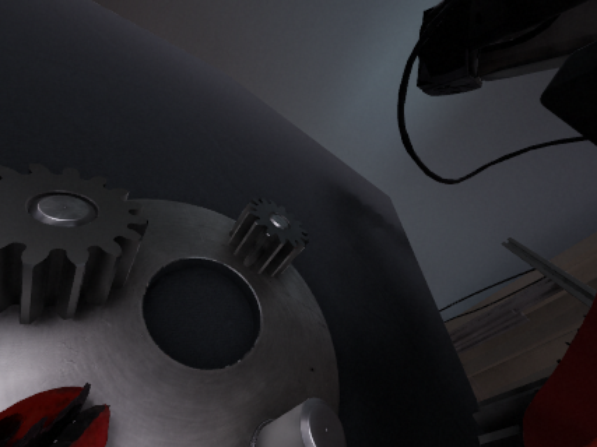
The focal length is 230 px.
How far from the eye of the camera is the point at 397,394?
0.14 meters

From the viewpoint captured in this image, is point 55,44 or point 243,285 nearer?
point 243,285

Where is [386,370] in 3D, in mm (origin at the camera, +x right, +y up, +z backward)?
(51, -89, -145)

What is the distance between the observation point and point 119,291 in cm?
7.4

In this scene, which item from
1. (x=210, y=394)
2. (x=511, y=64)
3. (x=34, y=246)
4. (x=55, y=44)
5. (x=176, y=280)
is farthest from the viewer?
(x=511, y=64)

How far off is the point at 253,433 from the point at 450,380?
17.6 centimetres

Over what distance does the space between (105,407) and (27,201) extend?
5.5cm

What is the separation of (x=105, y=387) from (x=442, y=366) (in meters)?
0.22

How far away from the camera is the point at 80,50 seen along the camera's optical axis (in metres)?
0.23

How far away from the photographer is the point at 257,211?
12.5 cm

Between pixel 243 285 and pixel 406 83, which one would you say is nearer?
pixel 243 285

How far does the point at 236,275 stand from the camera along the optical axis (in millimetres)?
117

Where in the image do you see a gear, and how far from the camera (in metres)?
[44, 267], 0.047 metres

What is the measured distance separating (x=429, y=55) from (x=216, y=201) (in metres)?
0.27

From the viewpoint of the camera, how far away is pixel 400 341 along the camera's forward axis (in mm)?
181

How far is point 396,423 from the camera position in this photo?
120 millimetres

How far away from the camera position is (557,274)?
778 millimetres

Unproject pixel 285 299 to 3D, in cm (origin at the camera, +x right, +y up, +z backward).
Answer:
(-0.9, -4.2, -12.4)
